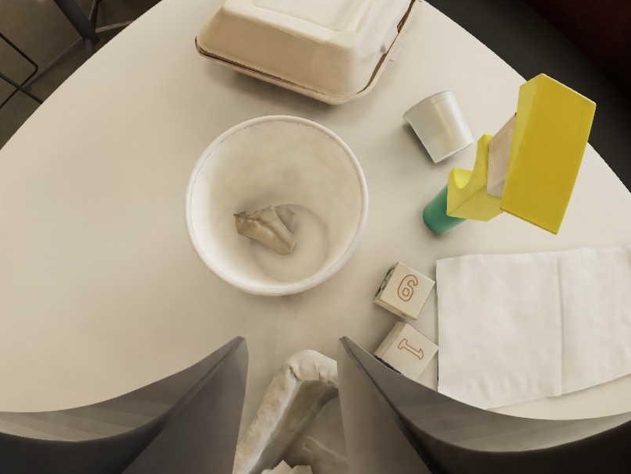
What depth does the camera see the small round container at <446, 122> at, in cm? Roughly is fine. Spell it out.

Twenty-six centimetres.

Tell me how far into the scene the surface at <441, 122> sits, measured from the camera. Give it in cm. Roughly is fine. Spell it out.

Twenty-six centimetres.

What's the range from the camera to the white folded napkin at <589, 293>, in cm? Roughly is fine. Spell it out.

Twenty-eight centimetres.

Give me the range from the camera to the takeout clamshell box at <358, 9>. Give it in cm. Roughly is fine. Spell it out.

Twenty-four centimetres.

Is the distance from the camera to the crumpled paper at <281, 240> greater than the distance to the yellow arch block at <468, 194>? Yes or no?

Yes.

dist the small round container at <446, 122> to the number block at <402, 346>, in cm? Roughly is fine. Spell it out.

Sixteen centimetres.

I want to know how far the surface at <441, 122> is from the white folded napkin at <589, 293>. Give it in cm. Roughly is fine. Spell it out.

Twenty centimetres.

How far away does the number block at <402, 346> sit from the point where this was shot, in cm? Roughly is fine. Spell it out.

Twenty-four centimetres.

